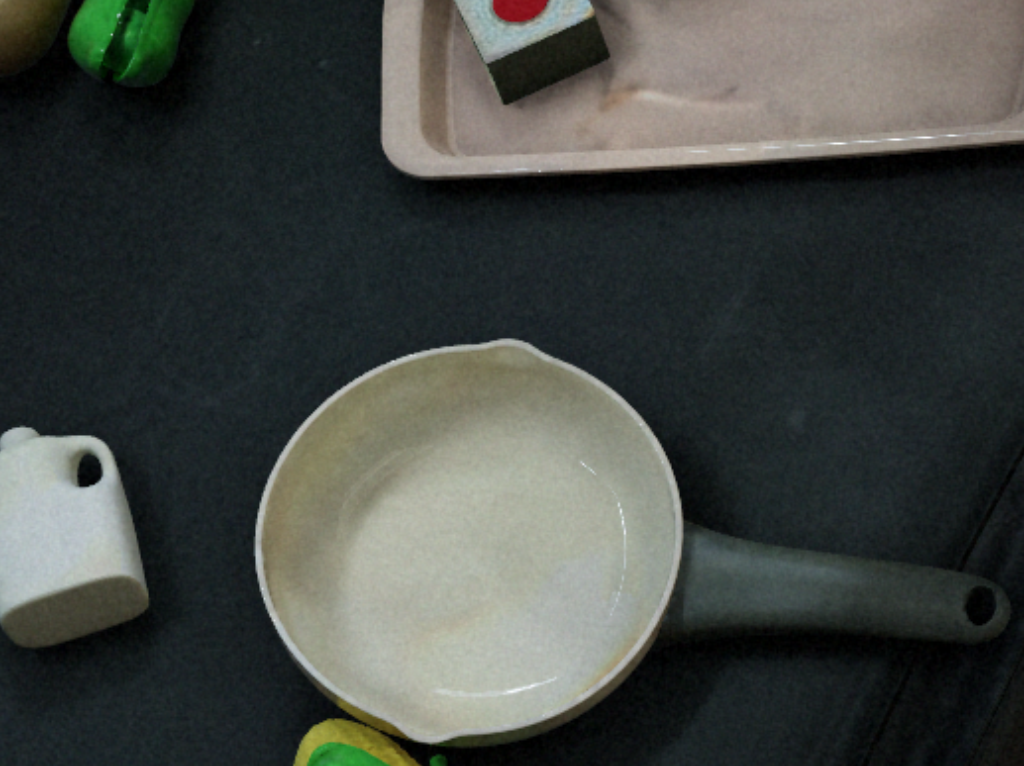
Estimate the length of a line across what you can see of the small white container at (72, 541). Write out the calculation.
True size ≈ 6.5 cm
Edge pixels: (36, 431), (79, 637)
Size in the image = √((79 - 36)² + (637 - 431)²) = 210 px
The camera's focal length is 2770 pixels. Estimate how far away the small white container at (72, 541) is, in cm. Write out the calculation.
Distance from the camera = focal length · true size / size in the image = 2770 · 6.5 / 210 = 85.7 cm
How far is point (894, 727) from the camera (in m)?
0.75
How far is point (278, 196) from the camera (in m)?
0.87
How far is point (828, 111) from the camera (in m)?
0.85
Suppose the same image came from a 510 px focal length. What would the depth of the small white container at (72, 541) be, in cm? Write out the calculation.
Distance from the camera = focal length · true size / size in the image = 510 · 6.5 / 210 = 15.8 cm
